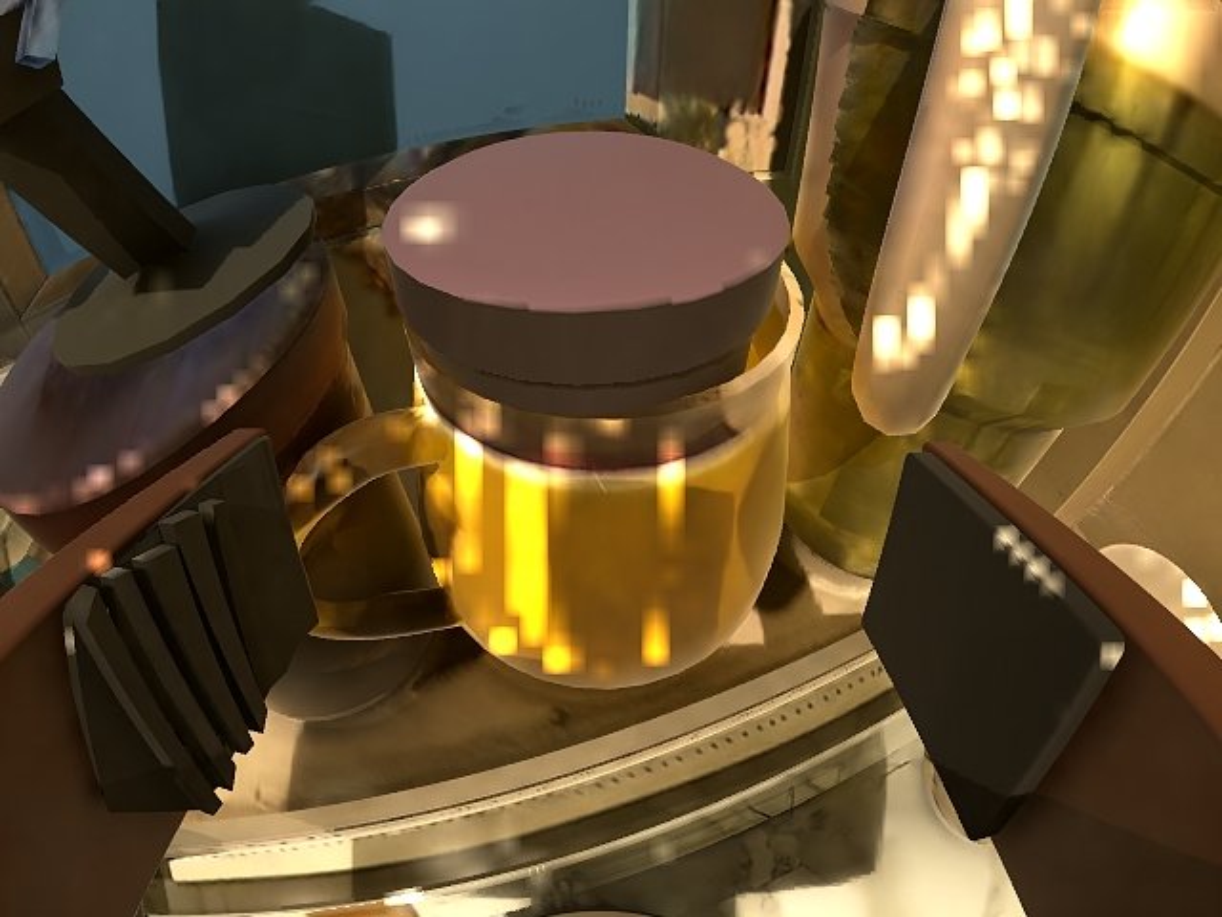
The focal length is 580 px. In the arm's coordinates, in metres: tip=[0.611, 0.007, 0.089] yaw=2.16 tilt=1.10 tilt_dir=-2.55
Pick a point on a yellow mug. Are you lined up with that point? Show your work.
Yellow mug: pixel (548, 593)
Going straight down, the gripper lands at: (595, 733)
Error right in the image ≈ -0.008 m
Error up in the image ≈ 0.013 m
Image right, in the arm's axes = (cos(yaw), sin(yaw)) = (cos(2.16), sin(2.16)) = (-0.556, 0.831)
Image up, in the arm's axes = (-sin(yaw), cos(yaw)) = (-0.831, -0.556)
Move = error right · image right + error up · image up = -0.008 · (-0.556, 0.831) + 0.013 · (-0.831, -0.556) = (-0.006, -0.014) m
New position = tip + move = (0.611, 0.007) + (-0.006, -0.014) = (0.605, -0.007) m
Distance to move = √((-0.006)² + (-0.014)²) = 0.015 m
Lined up (within 0.02 m)? 0.015 < 0.02, so yes
